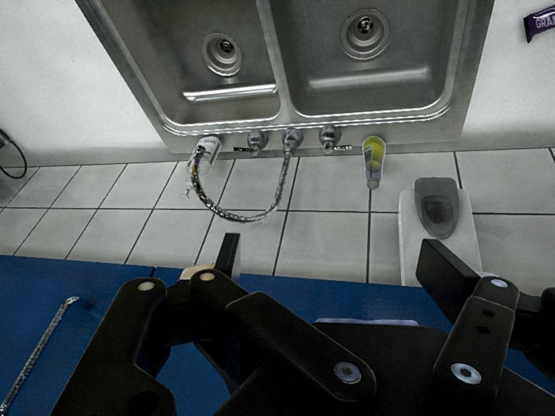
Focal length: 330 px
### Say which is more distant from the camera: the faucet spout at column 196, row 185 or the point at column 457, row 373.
The faucet spout at column 196, row 185.

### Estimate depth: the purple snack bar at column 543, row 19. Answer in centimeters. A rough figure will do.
58 cm.

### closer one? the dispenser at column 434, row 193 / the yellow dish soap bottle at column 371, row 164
The dispenser.

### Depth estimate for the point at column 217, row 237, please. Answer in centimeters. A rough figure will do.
84 cm.

